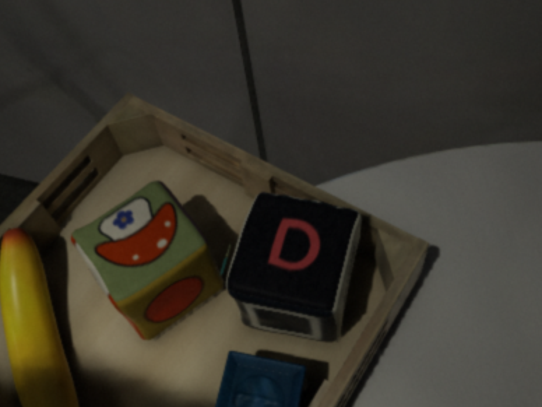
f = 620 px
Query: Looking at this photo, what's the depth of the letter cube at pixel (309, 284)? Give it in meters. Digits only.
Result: 0.418
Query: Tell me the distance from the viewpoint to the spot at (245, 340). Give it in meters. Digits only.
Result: 0.484
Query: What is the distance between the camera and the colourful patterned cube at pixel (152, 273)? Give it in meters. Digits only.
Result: 0.434
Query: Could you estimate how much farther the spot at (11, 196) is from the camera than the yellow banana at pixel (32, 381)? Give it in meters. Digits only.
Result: 1.058
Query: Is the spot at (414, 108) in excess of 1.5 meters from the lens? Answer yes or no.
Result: no
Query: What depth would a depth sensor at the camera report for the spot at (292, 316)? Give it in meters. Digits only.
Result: 0.433
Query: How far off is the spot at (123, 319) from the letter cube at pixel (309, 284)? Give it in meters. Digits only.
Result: 0.173
